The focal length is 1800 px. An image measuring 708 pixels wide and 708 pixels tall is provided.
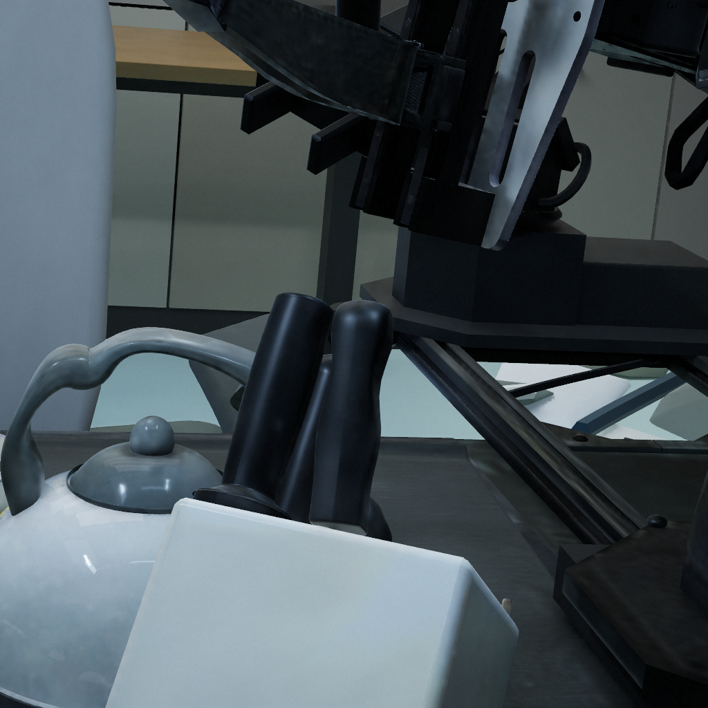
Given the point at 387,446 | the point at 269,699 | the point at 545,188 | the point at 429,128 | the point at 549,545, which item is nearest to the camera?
the point at 269,699

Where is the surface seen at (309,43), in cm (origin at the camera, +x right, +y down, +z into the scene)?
(-1.1, -7.7, 44.4)

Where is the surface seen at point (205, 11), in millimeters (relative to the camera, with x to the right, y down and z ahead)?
(-36, -84, 441)

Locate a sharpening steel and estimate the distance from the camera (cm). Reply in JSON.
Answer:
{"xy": [307, 315], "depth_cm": 42.2}

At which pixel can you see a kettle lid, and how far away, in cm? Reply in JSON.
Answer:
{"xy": [158, 469], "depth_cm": 59.7}

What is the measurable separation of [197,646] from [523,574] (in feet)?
1.280

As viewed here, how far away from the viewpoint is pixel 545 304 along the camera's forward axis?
1.109 meters

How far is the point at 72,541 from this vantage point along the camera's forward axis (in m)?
0.580

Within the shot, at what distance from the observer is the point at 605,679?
66.5 centimetres

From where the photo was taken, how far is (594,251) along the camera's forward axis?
3.780ft

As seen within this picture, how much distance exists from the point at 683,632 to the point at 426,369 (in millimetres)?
466

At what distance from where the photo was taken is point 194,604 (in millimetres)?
393

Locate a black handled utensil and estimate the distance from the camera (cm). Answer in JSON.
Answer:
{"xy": [341, 436], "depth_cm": 40.4}

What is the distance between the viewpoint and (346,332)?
41.0 centimetres

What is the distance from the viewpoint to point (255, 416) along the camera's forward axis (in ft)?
1.361

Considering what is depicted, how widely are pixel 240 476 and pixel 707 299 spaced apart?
0.769 m

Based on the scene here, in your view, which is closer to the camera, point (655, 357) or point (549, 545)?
point (549, 545)

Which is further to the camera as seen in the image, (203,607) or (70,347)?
(70,347)

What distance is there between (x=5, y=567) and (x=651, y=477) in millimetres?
426

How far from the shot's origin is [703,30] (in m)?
0.452
